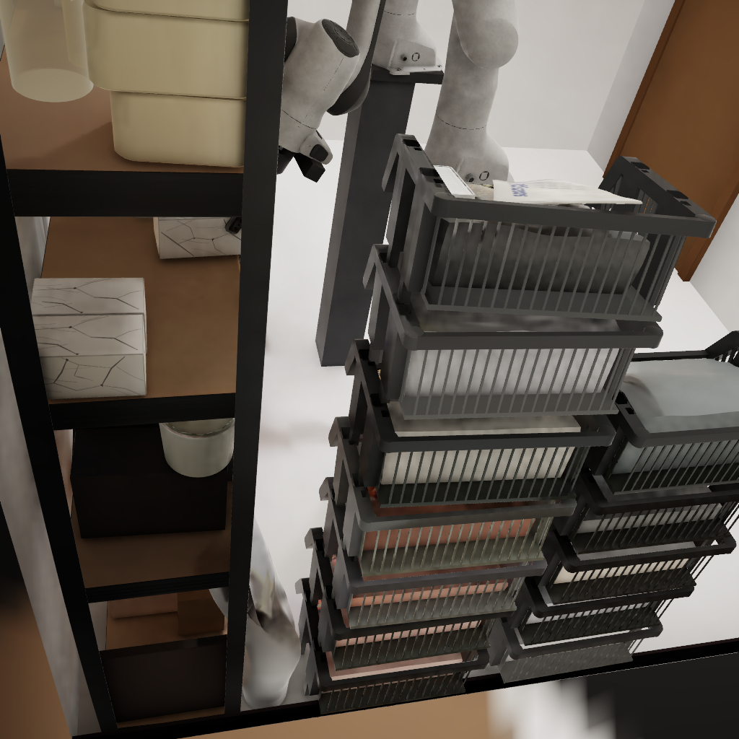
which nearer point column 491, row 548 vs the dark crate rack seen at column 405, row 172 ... dark crate rack seen at column 405, row 172
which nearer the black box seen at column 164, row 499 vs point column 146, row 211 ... point column 146, row 211
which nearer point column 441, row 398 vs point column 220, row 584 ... point column 441, row 398
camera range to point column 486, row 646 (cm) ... 178
